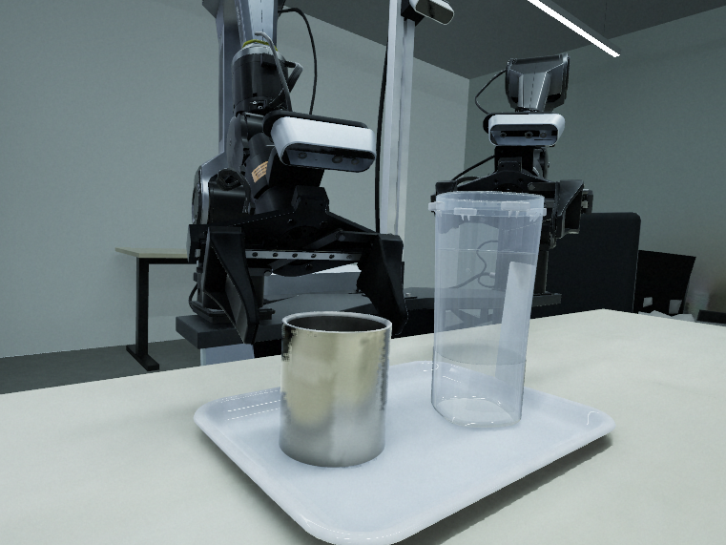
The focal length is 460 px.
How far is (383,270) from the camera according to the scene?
0.341 metres

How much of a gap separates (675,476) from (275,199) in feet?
1.061

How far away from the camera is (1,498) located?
0.745 ft

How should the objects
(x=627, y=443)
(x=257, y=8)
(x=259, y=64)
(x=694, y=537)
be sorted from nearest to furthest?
(x=694, y=537)
(x=627, y=443)
(x=259, y=64)
(x=257, y=8)

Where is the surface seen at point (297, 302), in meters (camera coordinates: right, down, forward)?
(-0.102, 0.046, 0.707)

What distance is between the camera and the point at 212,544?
202 millimetres

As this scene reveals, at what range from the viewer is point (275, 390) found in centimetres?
36.3

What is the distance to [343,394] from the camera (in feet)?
0.867

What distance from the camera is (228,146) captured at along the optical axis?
1.452ft

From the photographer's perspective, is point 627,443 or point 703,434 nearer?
point 627,443

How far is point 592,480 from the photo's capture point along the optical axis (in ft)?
0.896

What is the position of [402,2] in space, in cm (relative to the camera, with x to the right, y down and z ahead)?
(6.1, -42.5, 72.4)

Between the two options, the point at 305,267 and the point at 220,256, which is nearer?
the point at 220,256

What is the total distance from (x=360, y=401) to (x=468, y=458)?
3.22 inches

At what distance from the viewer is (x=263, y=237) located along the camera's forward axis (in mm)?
336

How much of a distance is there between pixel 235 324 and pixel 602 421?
27.0cm

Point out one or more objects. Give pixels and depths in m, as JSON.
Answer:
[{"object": "silver metal cup", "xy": [344, 385], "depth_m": 0.264}, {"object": "white tray", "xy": [393, 509], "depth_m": 0.230}, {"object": "clear plastic pitcher", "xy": [482, 387], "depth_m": 0.328}]

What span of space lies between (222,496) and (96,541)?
0.058 m
